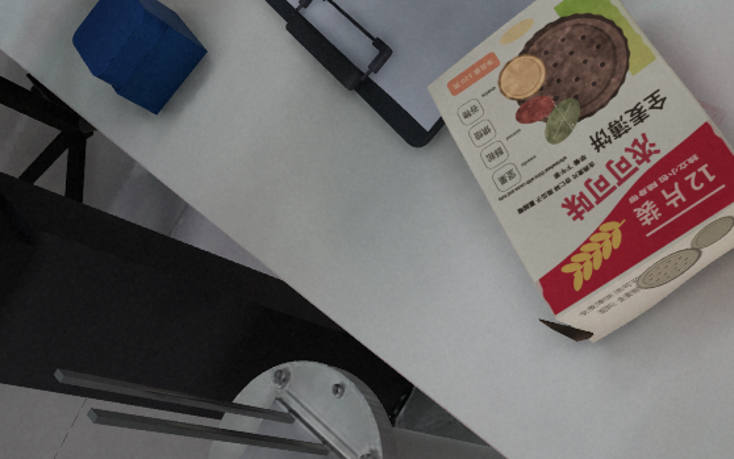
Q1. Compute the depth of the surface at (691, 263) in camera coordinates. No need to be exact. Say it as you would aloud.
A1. Thirty-six centimetres.

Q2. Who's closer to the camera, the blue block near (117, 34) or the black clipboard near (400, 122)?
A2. The black clipboard.

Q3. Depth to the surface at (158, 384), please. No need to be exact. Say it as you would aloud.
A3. Eighty-six centimetres.

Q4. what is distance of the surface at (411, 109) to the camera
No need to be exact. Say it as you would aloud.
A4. Fifty centimetres.

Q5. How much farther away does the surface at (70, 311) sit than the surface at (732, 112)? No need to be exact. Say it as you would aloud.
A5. Thirty-seven centimetres.

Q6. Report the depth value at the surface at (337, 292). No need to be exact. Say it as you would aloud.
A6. Forty-nine centimetres.

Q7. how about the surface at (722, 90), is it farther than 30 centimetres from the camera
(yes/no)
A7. Yes.

